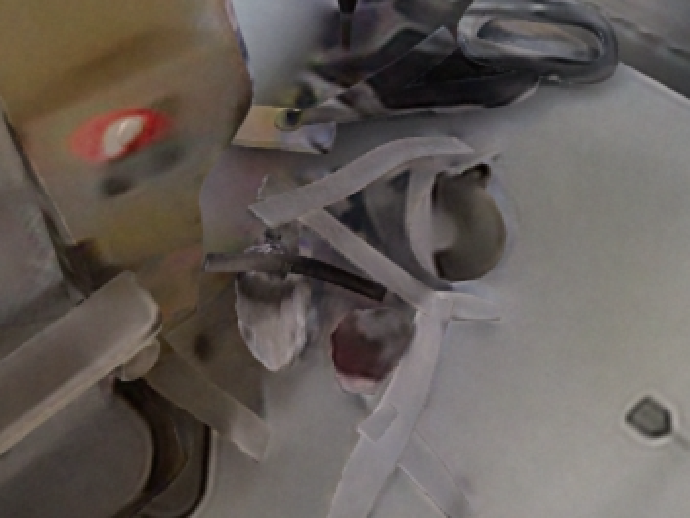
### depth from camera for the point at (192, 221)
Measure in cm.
24.8 cm.

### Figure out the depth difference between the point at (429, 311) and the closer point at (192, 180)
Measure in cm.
5.0 cm.

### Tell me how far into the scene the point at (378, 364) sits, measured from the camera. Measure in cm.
27.9 cm.

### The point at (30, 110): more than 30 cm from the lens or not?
No.

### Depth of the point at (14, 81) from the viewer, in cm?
18.6 cm.

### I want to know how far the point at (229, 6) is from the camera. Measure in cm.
22.2 cm.

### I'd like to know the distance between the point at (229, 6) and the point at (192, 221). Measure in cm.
5.6 cm.

